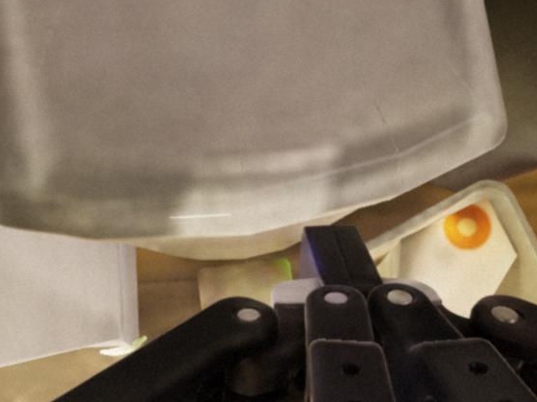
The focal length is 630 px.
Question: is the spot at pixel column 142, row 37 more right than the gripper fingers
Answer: No.

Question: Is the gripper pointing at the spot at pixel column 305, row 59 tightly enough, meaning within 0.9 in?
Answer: No.

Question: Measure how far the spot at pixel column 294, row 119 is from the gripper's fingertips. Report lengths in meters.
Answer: 0.105 m from the fingertips.

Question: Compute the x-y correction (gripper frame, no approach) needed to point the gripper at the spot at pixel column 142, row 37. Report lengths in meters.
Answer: It's 0.060 m left and 0.042 m up in the gripper's frame.

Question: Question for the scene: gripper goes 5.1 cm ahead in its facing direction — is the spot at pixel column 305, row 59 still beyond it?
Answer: Yes.

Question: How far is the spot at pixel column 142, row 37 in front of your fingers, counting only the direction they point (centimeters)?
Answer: Around 12.5 cm forward.

